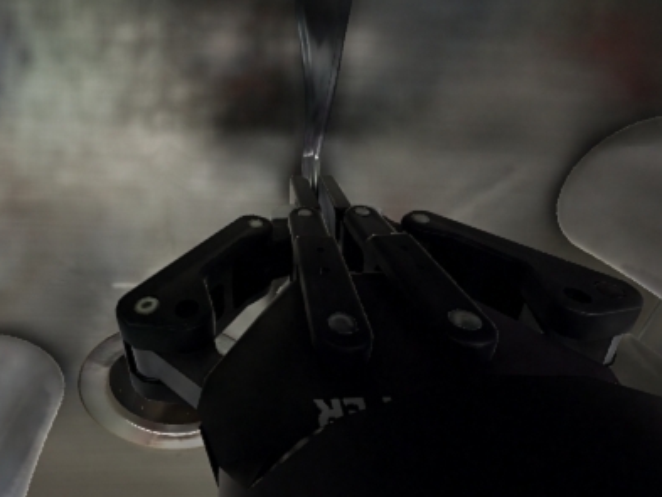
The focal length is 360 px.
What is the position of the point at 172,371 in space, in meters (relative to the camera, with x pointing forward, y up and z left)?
(0.080, -0.027, 0.037)

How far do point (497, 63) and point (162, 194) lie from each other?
161 millimetres

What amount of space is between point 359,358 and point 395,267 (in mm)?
31

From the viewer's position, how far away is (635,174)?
0.179m

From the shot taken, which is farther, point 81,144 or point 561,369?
point 81,144

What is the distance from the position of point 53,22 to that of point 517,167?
0.219 metres

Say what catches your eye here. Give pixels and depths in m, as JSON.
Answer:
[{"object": "metal spoon", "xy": [325, 19], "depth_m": 0.129}]

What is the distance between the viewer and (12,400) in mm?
160

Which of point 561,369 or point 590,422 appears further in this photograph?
point 561,369

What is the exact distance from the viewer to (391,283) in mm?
102

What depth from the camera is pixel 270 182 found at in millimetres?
168

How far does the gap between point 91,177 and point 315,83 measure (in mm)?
111

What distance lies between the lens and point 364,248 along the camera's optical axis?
0.117m

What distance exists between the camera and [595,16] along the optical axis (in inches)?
6.40

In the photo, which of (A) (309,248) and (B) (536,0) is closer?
(A) (309,248)

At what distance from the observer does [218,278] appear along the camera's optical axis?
0.100 metres

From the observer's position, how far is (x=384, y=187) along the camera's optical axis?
0.186 meters

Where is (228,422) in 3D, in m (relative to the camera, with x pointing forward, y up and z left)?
(0.066, -0.029, 0.019)
